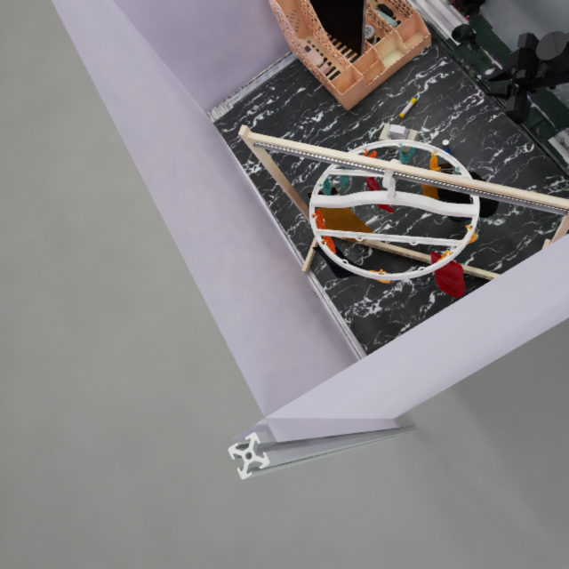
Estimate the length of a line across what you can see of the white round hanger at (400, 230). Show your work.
Real size ≈ 31.7 cm
Endpoints: (310, 203), (463, 249)
Apparent size = √((463 − 310)² + (249 − 203)²) = 160 px
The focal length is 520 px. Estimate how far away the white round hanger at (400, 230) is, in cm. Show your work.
Distance from the camera = focal length × real size / apparent size = 520 × 31.7 / 160 = 103.0 cm
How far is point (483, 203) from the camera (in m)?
1.105
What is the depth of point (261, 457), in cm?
45.1
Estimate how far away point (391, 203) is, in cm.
101.0
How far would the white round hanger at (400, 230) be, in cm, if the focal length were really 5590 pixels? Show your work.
Distance from the camera = focal length × real size / apparent size = 5590 × 31.7 / 160 = 1107.5 cm
